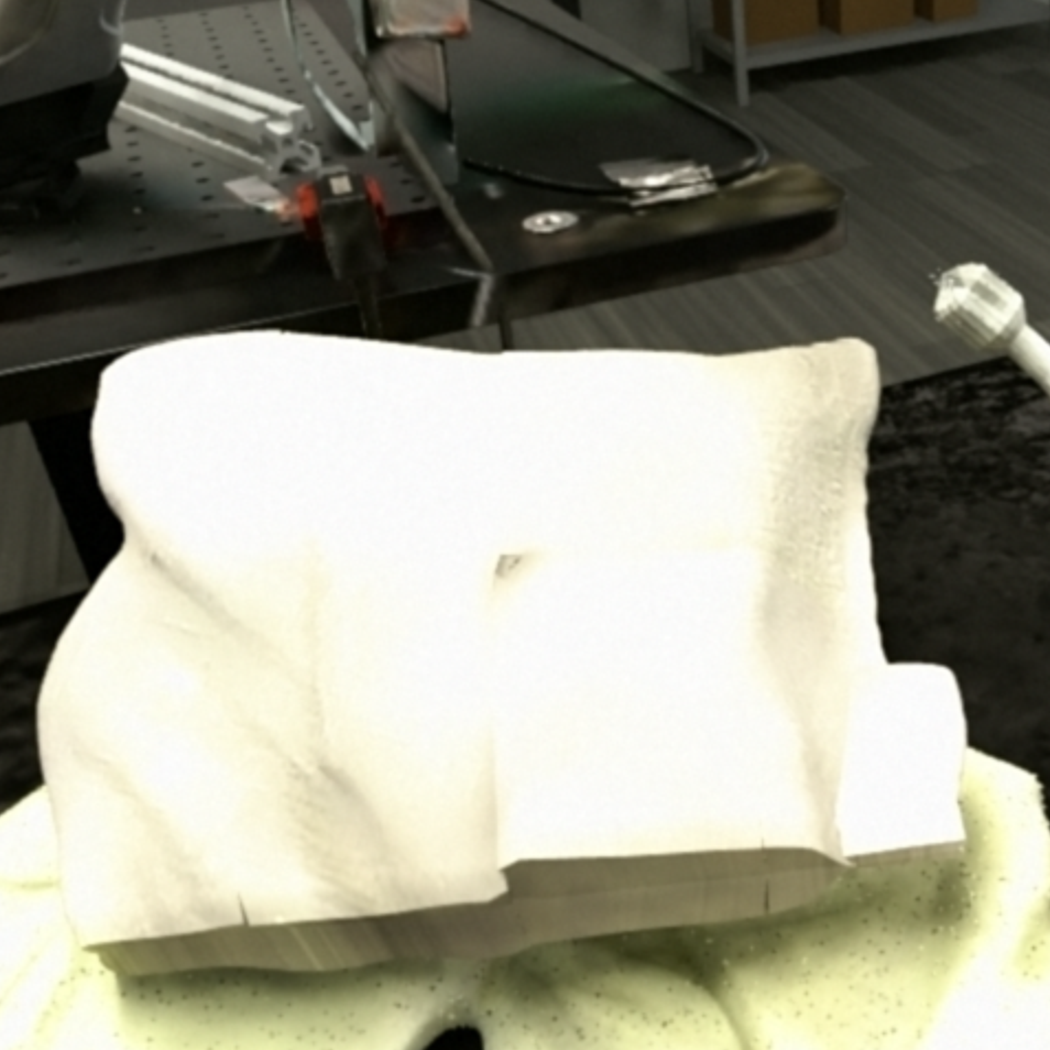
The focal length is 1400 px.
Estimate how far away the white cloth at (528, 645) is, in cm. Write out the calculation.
True span ≈ 17.8 cm
Edges: (53, 657), (880, 637)
Apparent span = √((880 - 53)² + (657 - 637)²) = 827 px
Depth = focal length × true span / apparent span = 1400 × 17.8 / 827 = 30.1 cm
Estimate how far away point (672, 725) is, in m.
0.276
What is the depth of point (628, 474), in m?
0.311
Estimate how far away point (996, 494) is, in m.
0.487
